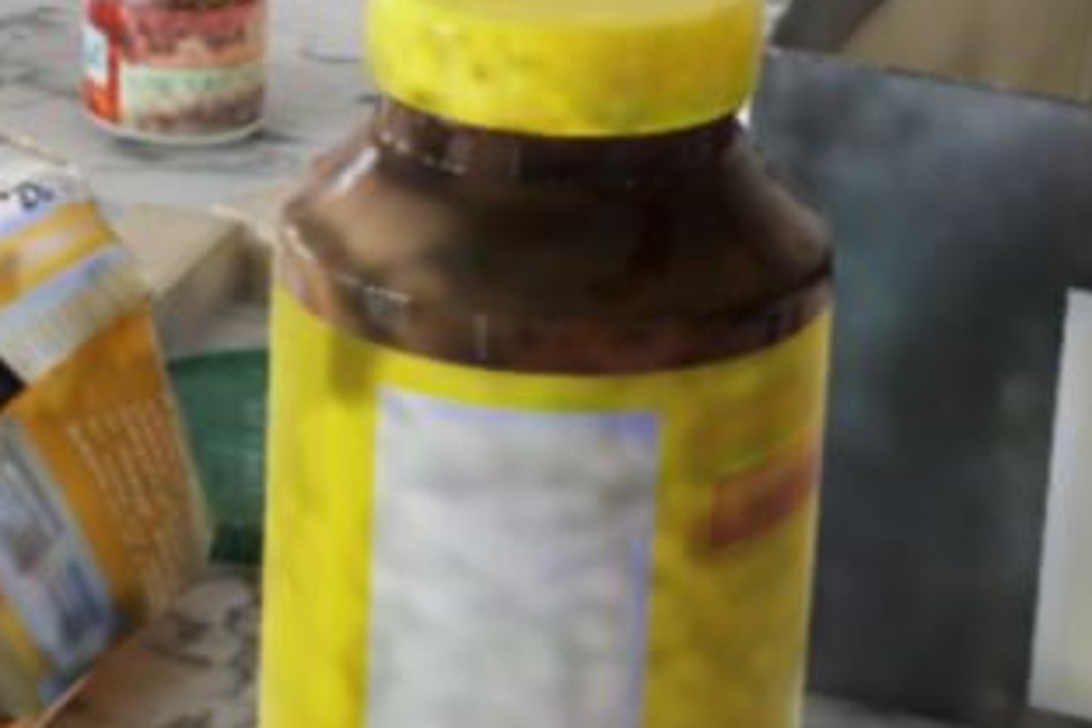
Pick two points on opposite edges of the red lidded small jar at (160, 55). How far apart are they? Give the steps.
Physical size ≈ 4.4 cm
Opposite edges: (84, 52), (265, 60)
Size in pixels = √((265 − 84)² + (60 − 52)²) = 181 px
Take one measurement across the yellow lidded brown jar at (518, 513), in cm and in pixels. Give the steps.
Physical size ≈ 7.8 cm
Opposite edges: (266, 505), (815, 523)
Size in pixels = √((815 − 266)² + (523 − 505)²) = 549 px
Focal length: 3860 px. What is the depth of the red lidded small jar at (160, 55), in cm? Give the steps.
Depth = focal length × physical size ÷ size in pixels = 3860 × 4.4 ÷ 181 = 93.8 cm
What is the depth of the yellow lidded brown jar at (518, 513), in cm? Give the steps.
Depth = focal length × physical size ÷ size in pixels = 3860 × 7.8 ÷ 549 = 54.8 cm
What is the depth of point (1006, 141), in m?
0.631
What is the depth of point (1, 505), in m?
0.629
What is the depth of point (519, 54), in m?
0.516
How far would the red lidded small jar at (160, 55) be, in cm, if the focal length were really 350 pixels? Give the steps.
Depth = focal length × physical size ÷ size in pixels = 350 × 4.4 ÷ 181 = 8.5 cm
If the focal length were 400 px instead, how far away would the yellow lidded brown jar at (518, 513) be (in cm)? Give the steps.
Depth = focal length × physical size ÷ size in pixels = 400 × 7.8 ÷ 549 = 5.7 cm
